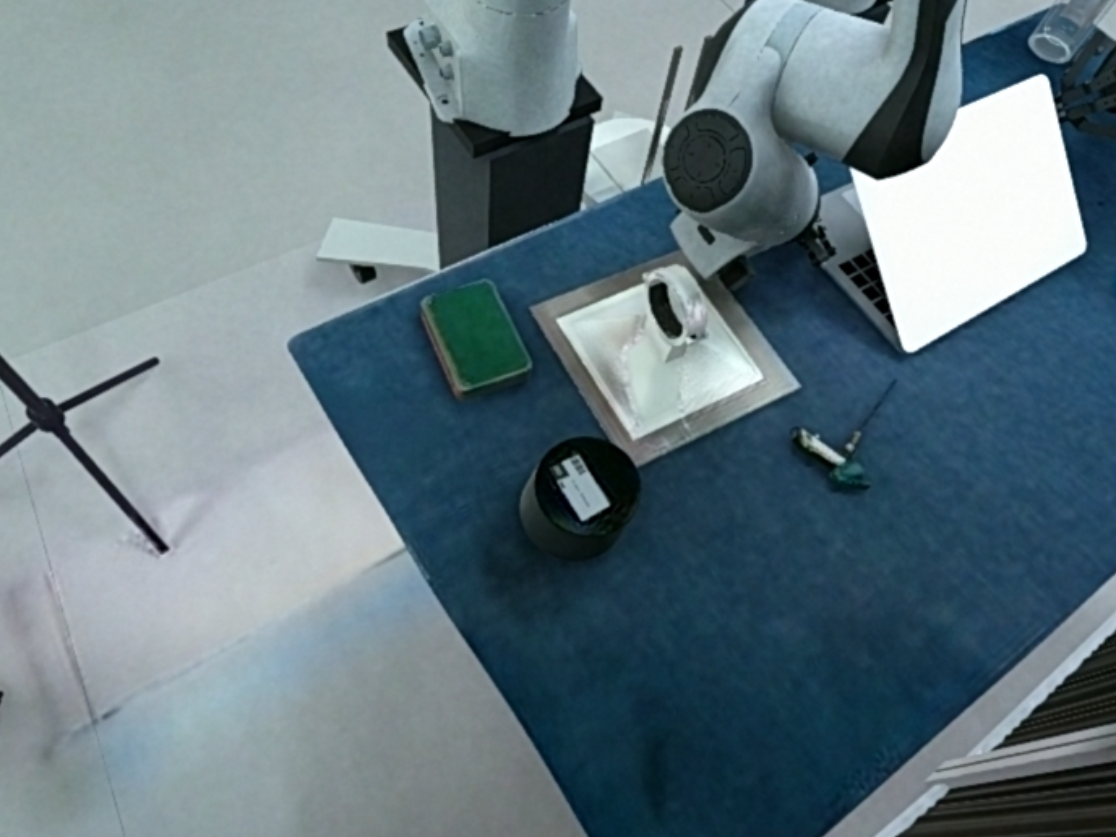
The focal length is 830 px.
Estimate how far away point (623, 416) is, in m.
0.76
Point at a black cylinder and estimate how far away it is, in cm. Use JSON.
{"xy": [566, 510], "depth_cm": 62.5}
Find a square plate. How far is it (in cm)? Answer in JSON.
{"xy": [662, 339], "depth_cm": 75.9}
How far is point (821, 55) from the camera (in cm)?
57.5
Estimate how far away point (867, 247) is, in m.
0.90
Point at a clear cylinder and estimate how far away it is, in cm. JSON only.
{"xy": [1082, 4], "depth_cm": 105.6}
